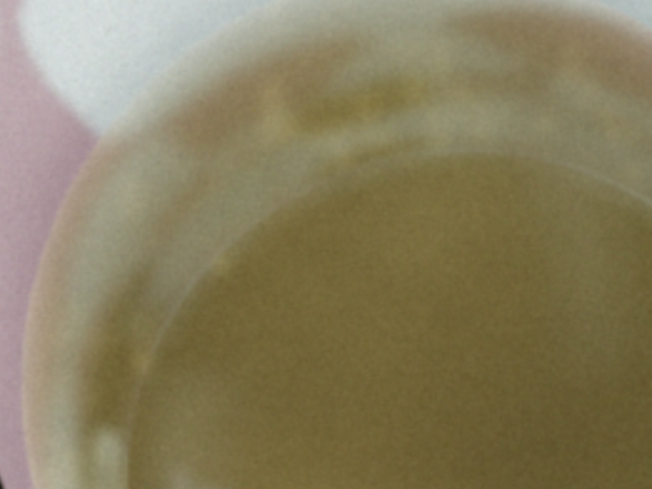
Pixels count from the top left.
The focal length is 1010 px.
Between the surface at [623, 303] and the brown bowl located at [420, 225], what's the distance?
=> 2.1 cm
Farther one, the brown bowl located at [420, 225] or the surface at [151, 116]?
1: the surface at [151, 116]
2: the brown bowl located at [420, 225]
=> 1
Tell me the distance from the viewpoint to the surface at [475, 318].
1: 20.1 cm
2: 9.5 cm
=> 2
Estimate the distance from the camera to the surface at [156, 397].
1: 5.8 cm
2: 9.7 cm
=> 2
What's the 3D distance the surface at [445, 345] to the surface at [520, 108]?
=> 2.5 cm
